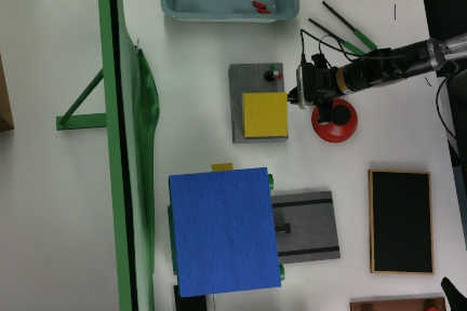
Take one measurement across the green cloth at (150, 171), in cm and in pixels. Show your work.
Physical size ≈ 46.4 cm
Opposite edges: (148, 64), (152, 274)
Size in the image = sqrt((152 - 148)^2 + (274 - 64)^2) = 210 px
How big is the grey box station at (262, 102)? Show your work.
Physical size ≈ 17.8 cm
Opposite edges: (261, 63), (264, 142)
Size in the image = sqrt((264 - 261)^2 + (142 - 63)^2) = 79 px
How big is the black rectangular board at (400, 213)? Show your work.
Physical size ≈ 22.9 cm
Opposite edges: (400, 170), (402, 274)
Size in the image = sqrt((402 - 400)^2 + (274 - 170)^2) = 104 px
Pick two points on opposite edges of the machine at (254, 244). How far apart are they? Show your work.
Physical size ≈ 21.6 cm
Opposite edges: (246, 168), (259, 289)
Size in the image = sqrt((259 - 246)^2 + (289 - 168)^2) = 122 px
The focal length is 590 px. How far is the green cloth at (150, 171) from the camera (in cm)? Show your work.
Distance = focal length * physical size / size in the image = 590 * 46.4 / 210 = 130.4 cm
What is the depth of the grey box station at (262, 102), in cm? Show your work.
Distance = focal length * physical size / size in the image = 590 * 17.8 / 79 = 132.9 cm
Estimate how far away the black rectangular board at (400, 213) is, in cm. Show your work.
Distance = focal length * physical size / size in the image = 590 * 22.9 / 104 = 129.9 cm
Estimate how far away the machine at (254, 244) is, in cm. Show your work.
Distance = focal length * physical size / size in the image = 590 * 21.6 / 122 = 104.5 cm
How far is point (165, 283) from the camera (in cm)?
127.3
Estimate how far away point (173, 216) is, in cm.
105.9
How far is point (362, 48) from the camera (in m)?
1.40
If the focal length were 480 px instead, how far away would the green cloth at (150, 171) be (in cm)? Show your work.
Distance = focal length * physical size / size in the image = 480 * 46.4 / 210 = 106.1 cm
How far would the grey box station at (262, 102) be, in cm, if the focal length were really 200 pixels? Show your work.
Distance = focal length * physical size / size in the image = 200 * 17.8 / 79 = 45.1 cm
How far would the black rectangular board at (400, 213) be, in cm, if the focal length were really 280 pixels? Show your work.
Distance = focal length * physical size / size in the image = 280 * 22.9 / 104 = 61.7 cm
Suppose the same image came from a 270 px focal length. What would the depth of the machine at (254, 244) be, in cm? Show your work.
Distance = focal length * physical size / size in the image = 270 * 21.6 / 122 = 47.8 cm
